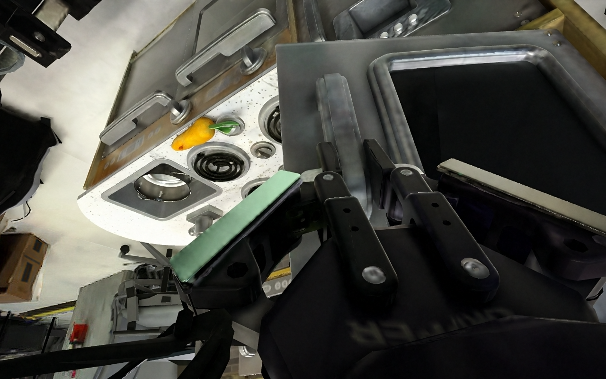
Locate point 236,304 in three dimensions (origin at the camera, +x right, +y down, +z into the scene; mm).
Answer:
(-18, 31, 83)

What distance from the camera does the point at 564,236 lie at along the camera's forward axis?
0.091 meters

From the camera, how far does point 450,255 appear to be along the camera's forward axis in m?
0.081

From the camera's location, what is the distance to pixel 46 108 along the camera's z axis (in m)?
1.209

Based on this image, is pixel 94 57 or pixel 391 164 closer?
pixel 391 164

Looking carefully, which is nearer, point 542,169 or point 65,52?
point 542,169

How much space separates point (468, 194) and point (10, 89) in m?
1.556

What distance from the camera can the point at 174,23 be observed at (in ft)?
3.063

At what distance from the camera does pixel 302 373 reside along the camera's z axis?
6.3 cm

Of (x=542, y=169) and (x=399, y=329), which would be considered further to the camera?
(x=542, y=169)

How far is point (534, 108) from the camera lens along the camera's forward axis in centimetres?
21.6

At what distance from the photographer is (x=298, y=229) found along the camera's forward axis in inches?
4.94

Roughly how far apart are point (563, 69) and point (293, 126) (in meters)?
0.200

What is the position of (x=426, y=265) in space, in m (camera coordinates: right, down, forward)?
(0.034, 0.021, 0.086)

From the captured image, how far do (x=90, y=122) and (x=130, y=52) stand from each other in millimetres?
431

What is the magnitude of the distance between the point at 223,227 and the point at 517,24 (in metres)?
0.343

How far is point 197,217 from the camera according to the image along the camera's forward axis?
2.748ft

